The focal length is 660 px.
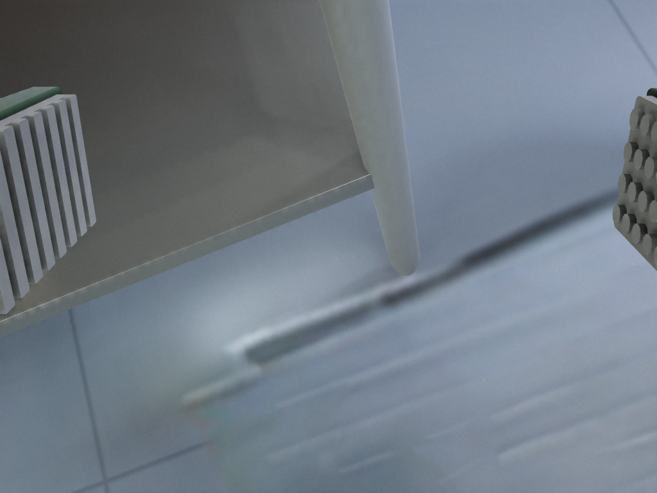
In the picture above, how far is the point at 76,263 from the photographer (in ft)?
1.863

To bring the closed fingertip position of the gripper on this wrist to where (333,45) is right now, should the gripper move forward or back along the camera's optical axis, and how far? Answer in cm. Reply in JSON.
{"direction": "forward", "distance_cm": 26.9}

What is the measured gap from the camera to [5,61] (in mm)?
654

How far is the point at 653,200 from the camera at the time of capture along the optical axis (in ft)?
0.305

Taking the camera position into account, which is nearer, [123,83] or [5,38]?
[123,83]

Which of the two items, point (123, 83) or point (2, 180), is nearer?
point (2, 180)

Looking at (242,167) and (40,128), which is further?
(242,167)

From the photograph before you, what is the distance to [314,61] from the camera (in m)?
0.593

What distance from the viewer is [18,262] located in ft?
0.284

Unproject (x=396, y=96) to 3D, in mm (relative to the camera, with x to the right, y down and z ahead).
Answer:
(46, -102, 446)

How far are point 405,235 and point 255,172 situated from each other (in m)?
0.192

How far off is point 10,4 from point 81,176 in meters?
0.682

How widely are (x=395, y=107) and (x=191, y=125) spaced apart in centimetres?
22.0

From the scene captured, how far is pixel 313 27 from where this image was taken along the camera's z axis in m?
0.605

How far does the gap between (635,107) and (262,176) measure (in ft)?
1.561

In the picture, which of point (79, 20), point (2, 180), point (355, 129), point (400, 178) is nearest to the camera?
point (2, 180)

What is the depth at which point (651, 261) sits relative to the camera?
96mm

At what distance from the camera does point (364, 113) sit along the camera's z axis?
0.447 meters

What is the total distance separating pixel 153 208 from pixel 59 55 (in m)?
0.204

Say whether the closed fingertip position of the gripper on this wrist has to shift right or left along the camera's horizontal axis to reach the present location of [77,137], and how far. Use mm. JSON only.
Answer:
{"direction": "left", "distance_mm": 44}

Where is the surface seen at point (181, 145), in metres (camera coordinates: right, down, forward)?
(-0.131, -0.090, 0.588)

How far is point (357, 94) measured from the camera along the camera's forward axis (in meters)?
0.425

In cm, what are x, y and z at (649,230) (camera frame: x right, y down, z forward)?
(4.7, -0.2, 9.6)

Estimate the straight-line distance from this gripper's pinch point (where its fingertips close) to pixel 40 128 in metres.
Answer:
0.053

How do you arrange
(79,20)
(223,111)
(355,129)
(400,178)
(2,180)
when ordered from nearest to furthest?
(2,180), (355,129), (400,178), (223,111), (79,20)

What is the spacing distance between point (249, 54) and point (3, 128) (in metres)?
0.549

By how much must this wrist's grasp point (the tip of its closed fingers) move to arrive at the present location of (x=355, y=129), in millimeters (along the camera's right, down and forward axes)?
(16, -66, 365)
